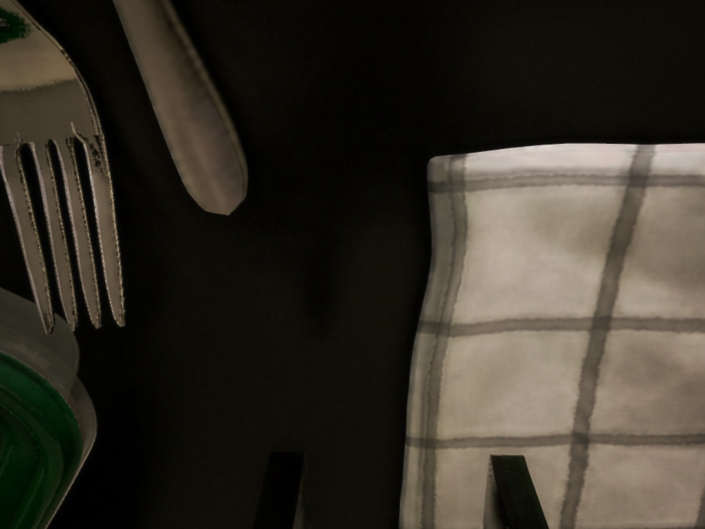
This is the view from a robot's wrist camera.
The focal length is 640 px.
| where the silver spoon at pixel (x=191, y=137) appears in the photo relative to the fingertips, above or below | Above. |
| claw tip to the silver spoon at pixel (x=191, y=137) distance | 8.2 cm. |
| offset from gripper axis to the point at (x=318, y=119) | 1.5 cm left, then 7.1 cm up. |
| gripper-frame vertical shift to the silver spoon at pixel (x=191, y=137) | 6.8 cm up. |
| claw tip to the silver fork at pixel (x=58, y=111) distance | 10.1 cm. |
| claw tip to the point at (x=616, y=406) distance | 6.1 cm. |
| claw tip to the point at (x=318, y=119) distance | 7.7 cm. |
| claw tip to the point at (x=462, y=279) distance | 4.5 cm. |
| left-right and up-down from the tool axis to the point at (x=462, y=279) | 1.5 cm right, then 3.6 cm up. |
